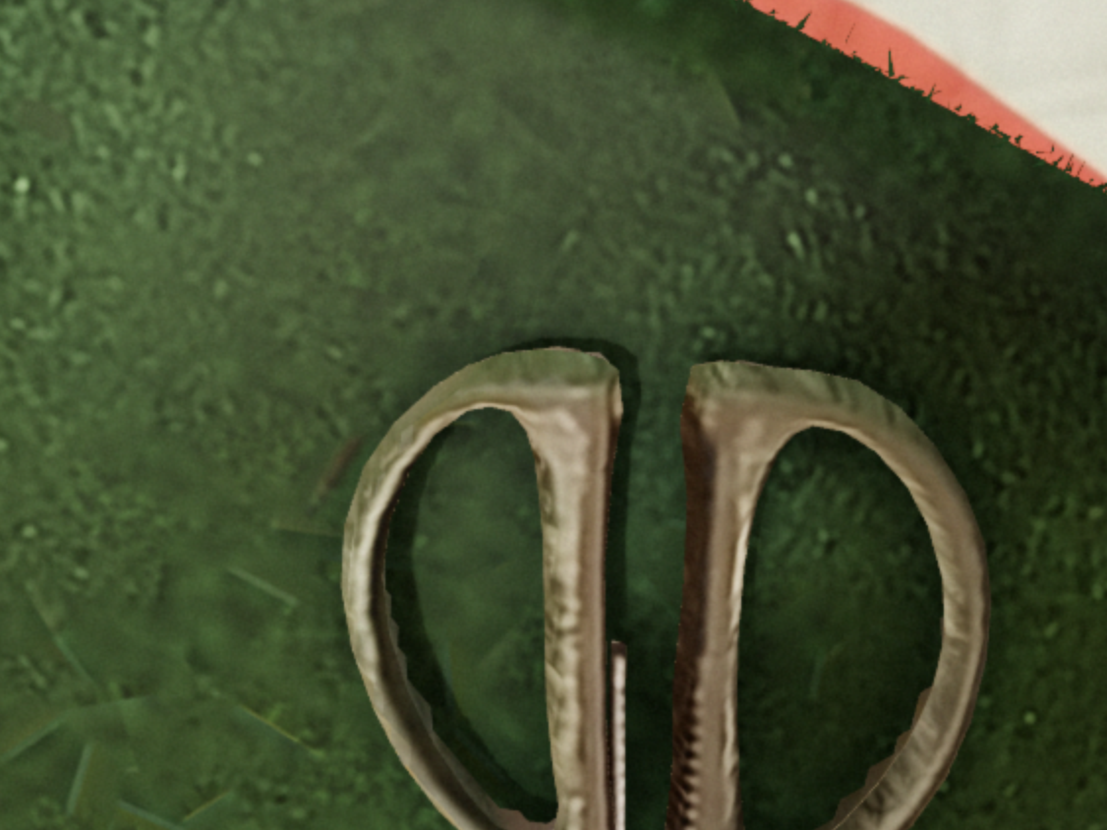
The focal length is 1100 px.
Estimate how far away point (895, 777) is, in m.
0.184
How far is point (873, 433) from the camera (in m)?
0.172
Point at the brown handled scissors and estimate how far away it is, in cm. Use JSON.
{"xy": [728, 476], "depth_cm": 17.3}
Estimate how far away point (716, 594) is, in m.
0.176
